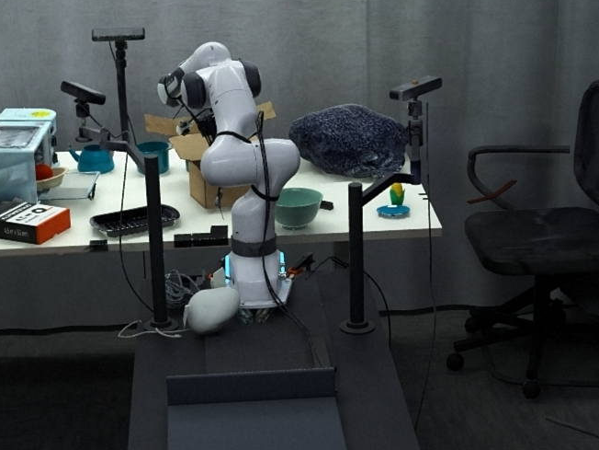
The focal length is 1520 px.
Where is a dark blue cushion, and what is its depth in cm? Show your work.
Location: (364, 148)
Opposite edges: (289, 130), (404, 149)
Apparent size = √((404 − 289)² + (149 − 130)²) = 117 px
True size ≈ 37.0 cm
Distance from the camera = focal length × true size / apparent size = 1520 × 37.0 / 117 = 480.7 cm
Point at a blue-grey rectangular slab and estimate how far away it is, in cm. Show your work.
Location: (276, 439)
Opposite edges: (168, 425), (338, 416)
Apparent size = √((338 − 168)² + (425 − 416)²) = 170 px
True size ≈ 36.7 cm
Distance from the camera = focal length × true size / apparent size = 1520 × 36.7 / 170 = 328.1 cm
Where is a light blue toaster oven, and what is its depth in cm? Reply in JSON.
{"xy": [6, 181], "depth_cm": 447.4}
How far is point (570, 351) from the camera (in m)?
5.29
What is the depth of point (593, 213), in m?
5.25
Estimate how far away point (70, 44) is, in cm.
525.6
